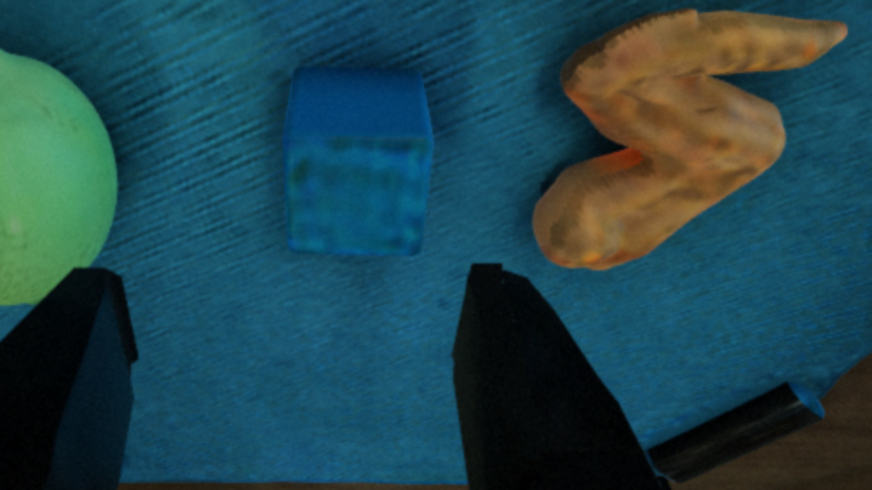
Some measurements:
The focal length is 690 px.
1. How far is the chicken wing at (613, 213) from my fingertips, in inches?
3 inches
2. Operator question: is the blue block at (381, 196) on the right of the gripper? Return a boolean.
true
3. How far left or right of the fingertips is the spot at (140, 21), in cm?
left 3 centimetres
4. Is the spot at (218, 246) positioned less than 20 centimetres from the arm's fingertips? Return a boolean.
true
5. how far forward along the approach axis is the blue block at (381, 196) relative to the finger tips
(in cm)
3 centimetres
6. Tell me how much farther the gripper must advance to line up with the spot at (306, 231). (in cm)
3 centimetres
